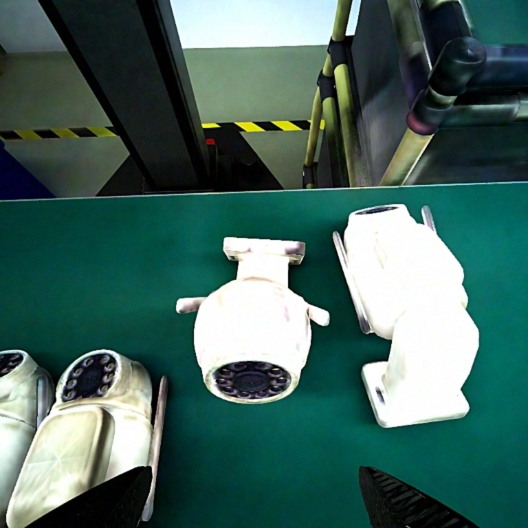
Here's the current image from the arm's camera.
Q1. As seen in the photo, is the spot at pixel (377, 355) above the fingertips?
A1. Yes.

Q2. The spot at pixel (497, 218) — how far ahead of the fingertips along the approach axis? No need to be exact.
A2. 26cm.

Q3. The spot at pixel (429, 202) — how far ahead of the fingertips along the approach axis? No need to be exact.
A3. 27cm.

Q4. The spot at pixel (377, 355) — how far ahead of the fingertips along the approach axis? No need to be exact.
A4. 19cm.

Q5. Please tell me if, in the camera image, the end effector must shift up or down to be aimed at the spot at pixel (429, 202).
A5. The answer is up.

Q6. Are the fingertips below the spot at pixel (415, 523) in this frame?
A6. No.

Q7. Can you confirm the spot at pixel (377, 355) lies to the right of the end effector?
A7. Yes.

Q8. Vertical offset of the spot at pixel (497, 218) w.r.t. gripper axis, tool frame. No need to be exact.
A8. I'd say 12cm up.

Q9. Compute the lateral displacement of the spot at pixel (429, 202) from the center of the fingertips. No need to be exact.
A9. My estimate is 21cm to the right.

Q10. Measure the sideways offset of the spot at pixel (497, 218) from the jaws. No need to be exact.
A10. My estimate is 29cm to the right.

